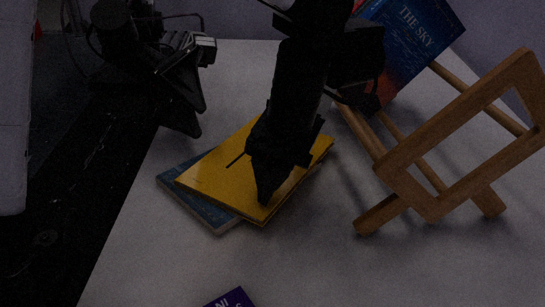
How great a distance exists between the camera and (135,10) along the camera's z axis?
645 mm

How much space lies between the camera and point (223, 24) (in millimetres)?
1146

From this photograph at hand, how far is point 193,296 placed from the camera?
0.44 m

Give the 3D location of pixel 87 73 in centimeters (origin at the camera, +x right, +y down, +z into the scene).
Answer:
(-42.6, -18.4, 89.8)

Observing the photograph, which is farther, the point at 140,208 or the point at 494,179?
the point at 140,208

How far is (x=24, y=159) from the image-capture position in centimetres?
30.9

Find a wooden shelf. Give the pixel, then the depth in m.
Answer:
[528, 85], 0.418 m

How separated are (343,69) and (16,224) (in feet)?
1.11

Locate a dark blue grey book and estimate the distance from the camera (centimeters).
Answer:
(215, 224), 50.6 centimeters

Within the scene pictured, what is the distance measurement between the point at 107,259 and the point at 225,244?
144 millimetres

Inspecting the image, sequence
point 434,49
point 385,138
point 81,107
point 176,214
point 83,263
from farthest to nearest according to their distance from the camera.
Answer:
point 81,107 > point 385,138 > point 434,49 > point 176,214 > point 83,263

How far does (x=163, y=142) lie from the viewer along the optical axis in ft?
2.24

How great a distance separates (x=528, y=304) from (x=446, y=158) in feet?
0.90

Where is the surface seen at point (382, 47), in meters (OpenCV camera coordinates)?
(0.123, -0.118, 0.436)

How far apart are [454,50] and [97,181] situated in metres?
0.98

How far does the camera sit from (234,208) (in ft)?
1.69

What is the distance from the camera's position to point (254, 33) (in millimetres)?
1163

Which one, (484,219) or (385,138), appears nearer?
(484,219)

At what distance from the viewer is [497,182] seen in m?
0.61
